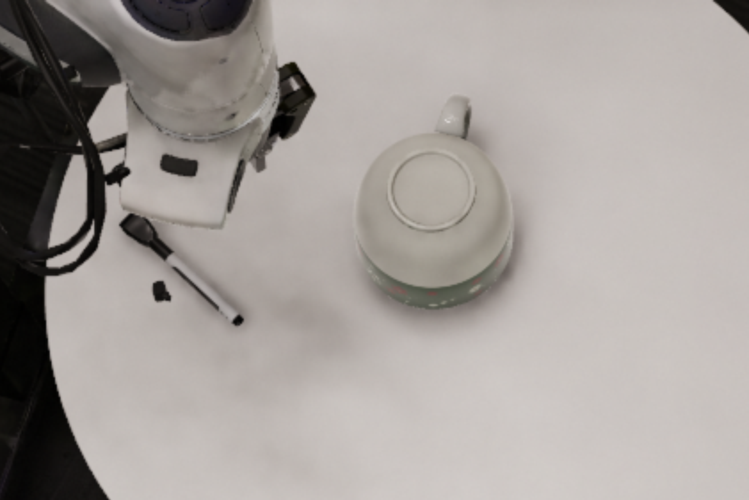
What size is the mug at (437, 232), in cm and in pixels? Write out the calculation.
True size ≈ 13.0 cm
Opposite edges: (399, 140), (466, 302)
Size in pixels = sqrt((466 - 399)^2 + (302 - 140)^2) = 175 px
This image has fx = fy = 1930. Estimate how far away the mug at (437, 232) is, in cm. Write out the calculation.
Distance from the camera = focal length * true size / size in pixels = 1930 * 13.0 / 175 = 143.4 cm
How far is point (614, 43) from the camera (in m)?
1.493
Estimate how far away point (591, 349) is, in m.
1.430
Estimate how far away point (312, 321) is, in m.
1.445
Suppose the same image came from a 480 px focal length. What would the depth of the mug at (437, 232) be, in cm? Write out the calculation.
Distance from the camera = focal length * true size / size in pixels = 480 * 13.0 / 175 = 35.7 cm
